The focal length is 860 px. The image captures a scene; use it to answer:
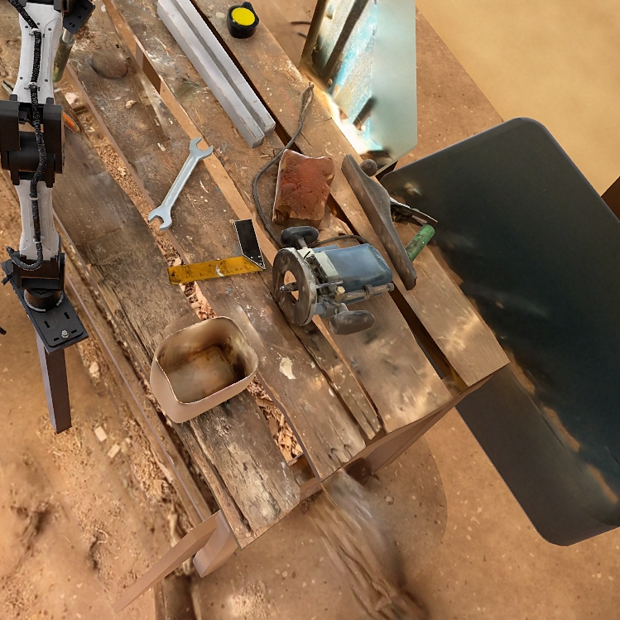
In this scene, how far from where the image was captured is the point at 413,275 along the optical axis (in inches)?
70.52

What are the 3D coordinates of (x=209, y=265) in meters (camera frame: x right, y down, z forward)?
(-0.204, -0.091, 1.758)

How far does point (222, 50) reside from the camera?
77.13 inches

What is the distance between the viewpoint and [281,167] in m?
1.868

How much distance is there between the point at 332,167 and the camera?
6.191ft

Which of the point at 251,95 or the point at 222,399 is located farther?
the point at 251,95

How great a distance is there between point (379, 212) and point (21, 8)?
82.8cm

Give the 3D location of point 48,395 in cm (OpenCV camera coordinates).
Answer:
(-63.2, 20.6, 208.2)

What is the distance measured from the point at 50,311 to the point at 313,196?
0.584 meters

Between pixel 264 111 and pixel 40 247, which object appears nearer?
pixel 40 247

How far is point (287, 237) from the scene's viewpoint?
175.3 cm

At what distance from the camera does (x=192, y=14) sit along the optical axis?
1985mm

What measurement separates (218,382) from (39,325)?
13.73 inches

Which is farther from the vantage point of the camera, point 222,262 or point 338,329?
point 222,262

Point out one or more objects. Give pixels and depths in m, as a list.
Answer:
- plastic container (216, 347): 1.680 m
- open end wrench (178, 185): 1.817 m
- hand plane (357, 175): 1.872 m
- blue electric router (347, 271): 1.700 m
- tape measure (241, 17): 2.011 m

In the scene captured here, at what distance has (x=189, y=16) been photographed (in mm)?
1981

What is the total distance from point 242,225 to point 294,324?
0.250 meters

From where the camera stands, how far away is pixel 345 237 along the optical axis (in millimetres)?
1855
